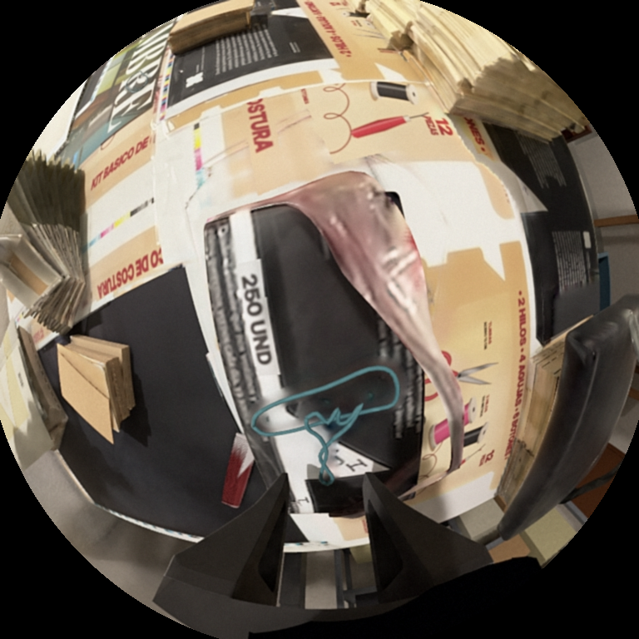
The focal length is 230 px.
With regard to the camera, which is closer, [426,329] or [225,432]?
[426,329]

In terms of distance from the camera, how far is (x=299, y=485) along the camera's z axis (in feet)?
0.426

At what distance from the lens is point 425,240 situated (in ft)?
0.529

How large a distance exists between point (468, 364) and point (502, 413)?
9.7 centimetres

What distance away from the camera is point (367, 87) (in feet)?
0.450

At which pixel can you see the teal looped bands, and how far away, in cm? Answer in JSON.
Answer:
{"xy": [353, 417], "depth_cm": 11.2}

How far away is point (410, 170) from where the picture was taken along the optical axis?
15.2cm

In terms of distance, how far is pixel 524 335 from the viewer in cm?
17.3

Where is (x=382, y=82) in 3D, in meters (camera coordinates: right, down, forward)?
(0.062, -0.234, 0.135)

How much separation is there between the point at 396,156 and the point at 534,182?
0.182m

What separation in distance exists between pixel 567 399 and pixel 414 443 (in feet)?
0.454

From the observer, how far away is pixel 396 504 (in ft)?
0.206

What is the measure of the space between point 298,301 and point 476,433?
239 millimetres

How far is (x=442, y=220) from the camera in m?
0.158

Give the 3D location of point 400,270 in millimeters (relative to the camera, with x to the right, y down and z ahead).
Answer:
(30, -18, 82)

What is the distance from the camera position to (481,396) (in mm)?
182

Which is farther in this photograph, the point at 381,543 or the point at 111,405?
the point at 111,405
